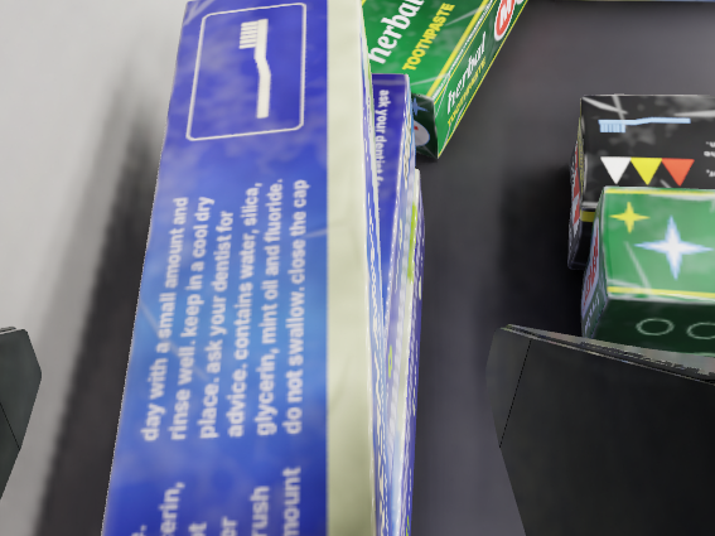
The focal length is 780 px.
Input: how far is the surface at (402, 317) from the surface at (429, 343) in real life
(Unit: meters)
Output: 0.042 m
Input: how far is the surface at (406, 109) from the surface at (256, 212) in real life
(Unit: meters)
Output: 0.077 m
Input: how far is the surface at (106, 278) from the surface at (574, 389) in real life
(Unit: meters)
Output: 0.160 m
Input: Determine whether the surface at (402, 317) is located at a distance greater than 0.1 m from the camera. (yes/no)
Output: yes
Input: Tell me how far into the scene the surface at (406, 109) sits, measured from the camera. (Unit: meters)
Output: 0.225 m
Input: please estimate depth for the surface at (574, 389)
(Unit: meters)
Output: 0.092 m
Input: Tell me the distance between the camera and the surface at (106, 278). (Unit: meters)
Output: 0.219 m
